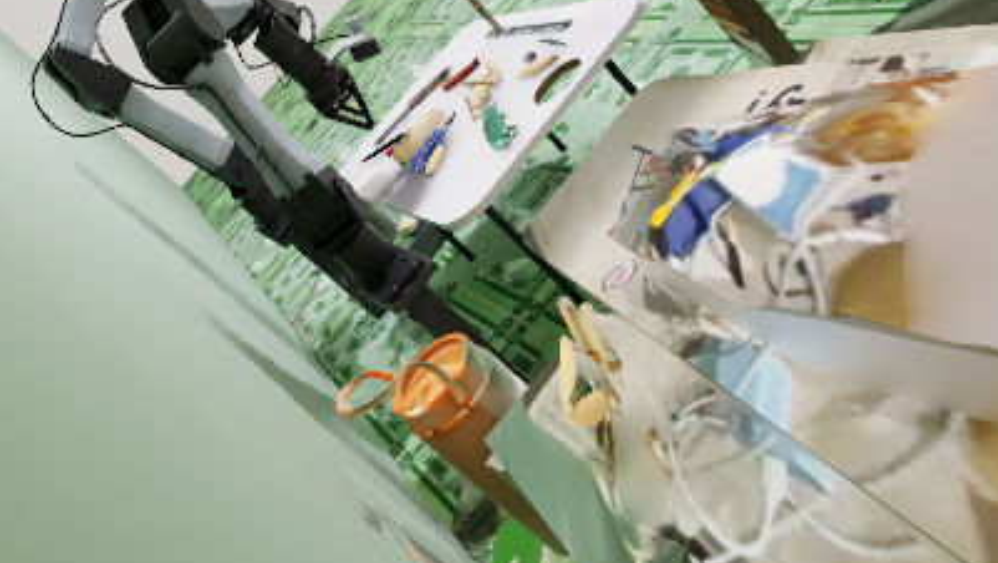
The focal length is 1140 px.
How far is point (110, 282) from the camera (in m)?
1.08
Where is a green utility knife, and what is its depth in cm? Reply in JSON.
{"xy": [496, 115], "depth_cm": 151.9}
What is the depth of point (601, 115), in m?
1.95
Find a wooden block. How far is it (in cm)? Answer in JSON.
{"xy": [426, 130], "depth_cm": 170.1}
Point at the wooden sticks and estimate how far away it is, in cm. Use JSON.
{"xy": [598, 347], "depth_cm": 100.2}
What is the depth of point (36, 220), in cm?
105.8
